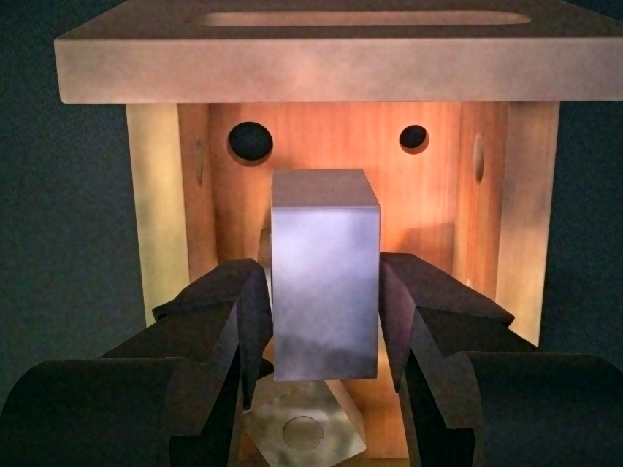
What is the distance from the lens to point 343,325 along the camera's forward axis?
16.6 centimetres

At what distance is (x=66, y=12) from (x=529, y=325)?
191mm

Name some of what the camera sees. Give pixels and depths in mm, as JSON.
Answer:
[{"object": "small block", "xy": [333, 315], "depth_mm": 165}]

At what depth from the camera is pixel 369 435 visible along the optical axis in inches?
13.53

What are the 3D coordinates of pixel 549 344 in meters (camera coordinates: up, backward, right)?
(-0.046, -0.341, 0.099)

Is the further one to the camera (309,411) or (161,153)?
(309,411)

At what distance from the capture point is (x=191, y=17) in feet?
0.646

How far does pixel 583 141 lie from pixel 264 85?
183mm

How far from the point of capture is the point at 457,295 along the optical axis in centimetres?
14.3

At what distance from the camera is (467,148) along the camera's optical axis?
285 millimetres

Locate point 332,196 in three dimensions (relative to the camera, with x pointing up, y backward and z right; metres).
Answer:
(0.007, -0.167, 0.004)

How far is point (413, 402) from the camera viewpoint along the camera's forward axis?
5.80 inches

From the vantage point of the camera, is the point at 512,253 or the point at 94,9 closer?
the point at 512,253

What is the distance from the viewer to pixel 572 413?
0.327ft

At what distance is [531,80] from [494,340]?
6.4 cm

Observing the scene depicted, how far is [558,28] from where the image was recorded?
0.577 ft

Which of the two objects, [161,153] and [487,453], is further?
[161,153]

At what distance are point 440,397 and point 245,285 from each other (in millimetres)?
47
